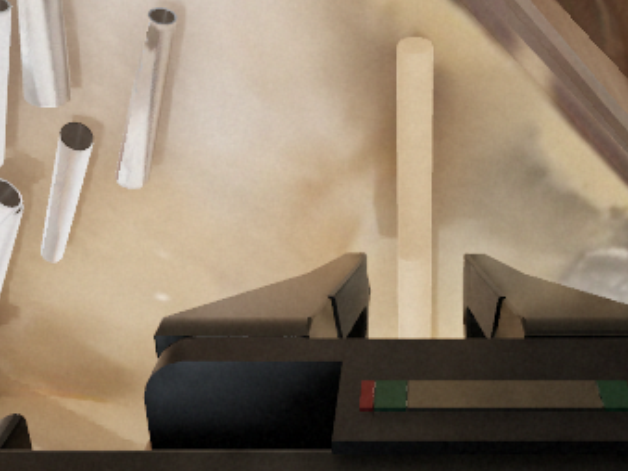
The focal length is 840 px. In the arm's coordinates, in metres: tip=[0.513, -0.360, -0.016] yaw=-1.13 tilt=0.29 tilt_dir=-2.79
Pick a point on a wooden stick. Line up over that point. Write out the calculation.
Wooden stick: at (410, 306)
Going straight down, the gripper lands at: (416, 253)
Offset right in the picture ≈ -0.002 m
Offset up in the picture ≈ -0.018 m
Picture right, in the arm's axes = (cos(yaw), sin(yaw)) = (cos(-1.13), sin(-1.13)) = (0.427, -0.904)
Picture up, in the arm's axes = (-sin(yaw), cos(yaw)) = (0.904, 0.427)
Move = offset right × picture right + offset up × picture up = -0.002 × (0.427, -0.904) + (-0.018) × (0.904, 0.427) = (-0.017, -0.006) m
New position = tip + move = (0.513, -0.360) + (-0.017, -0.006) = (0.496, -0.366) m
Length of the move = √((-0.017)² + (-0.006)²) = 0.018 m
Lined up before moving (within 0.02 m)? 0.018 < 0.02, so yes
